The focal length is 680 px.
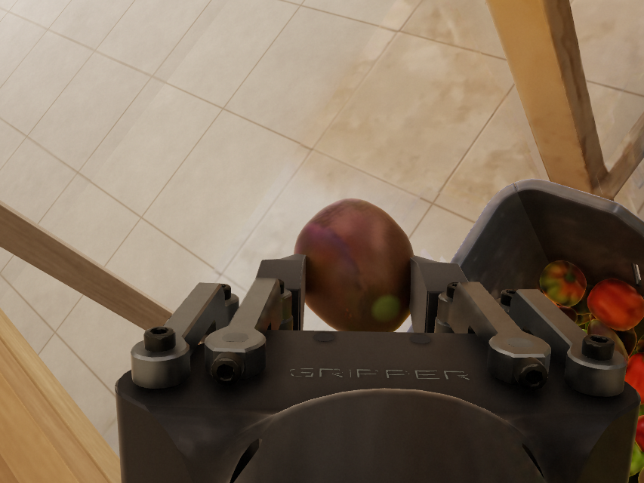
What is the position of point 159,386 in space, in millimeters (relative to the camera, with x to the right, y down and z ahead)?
(-28, 25, 117)

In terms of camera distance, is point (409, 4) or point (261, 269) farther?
point (409, 4)

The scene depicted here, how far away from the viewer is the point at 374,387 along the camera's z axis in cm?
12.0

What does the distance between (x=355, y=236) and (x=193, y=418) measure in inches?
4.42

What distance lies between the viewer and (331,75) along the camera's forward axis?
2050 millimetres

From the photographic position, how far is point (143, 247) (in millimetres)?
2104

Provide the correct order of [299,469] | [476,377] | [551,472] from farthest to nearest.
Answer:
[476,377], [551,472], [299,469]

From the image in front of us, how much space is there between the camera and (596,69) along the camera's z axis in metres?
1.625

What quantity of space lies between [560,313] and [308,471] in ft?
0.261

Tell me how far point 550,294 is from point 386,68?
141.8 centimetres

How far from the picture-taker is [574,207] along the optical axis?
0.561 m

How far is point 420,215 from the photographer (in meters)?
1.675

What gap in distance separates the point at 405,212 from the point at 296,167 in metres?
0.400

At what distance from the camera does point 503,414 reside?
4.37 inches

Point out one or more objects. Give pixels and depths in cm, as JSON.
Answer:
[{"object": "brownish-purple oval fruit", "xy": [352, 239], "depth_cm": 21.3}]

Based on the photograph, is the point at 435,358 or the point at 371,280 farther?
the point at 371,280

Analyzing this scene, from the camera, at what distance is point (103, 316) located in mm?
2049

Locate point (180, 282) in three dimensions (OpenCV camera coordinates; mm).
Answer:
(-406, 118, 1962)
